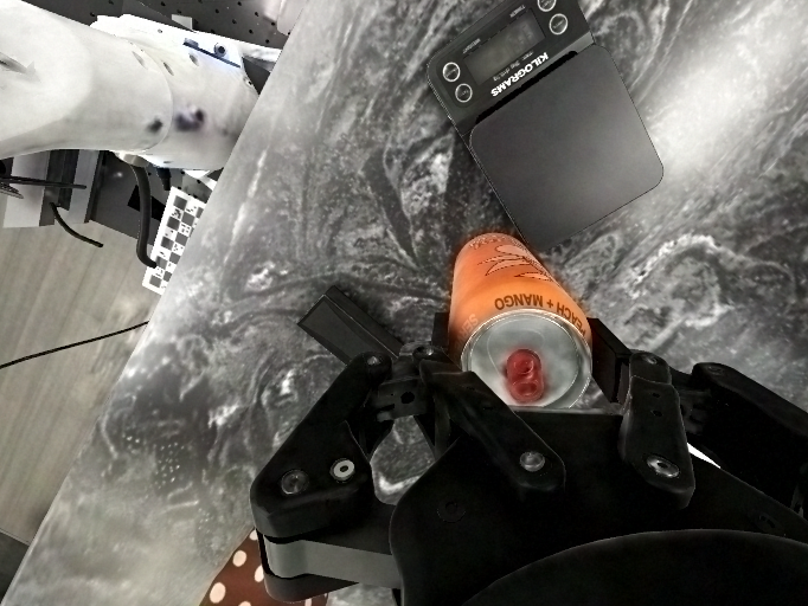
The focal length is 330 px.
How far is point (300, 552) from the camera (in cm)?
6.6
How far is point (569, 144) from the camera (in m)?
0.278
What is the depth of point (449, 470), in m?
0.073
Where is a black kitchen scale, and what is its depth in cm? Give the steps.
Pixel: (582, 143)
Edge pixels: (486, 13), (606, 215)
Span in the image = sqrt((606 - 486)^2 + (215 - 13)^2) = 235 px
Actual span ≈ 19.4 cm
Distance from the camera = focal length * actual span / span in the image = 330 * 19.4 / 235 = 27.2 cm
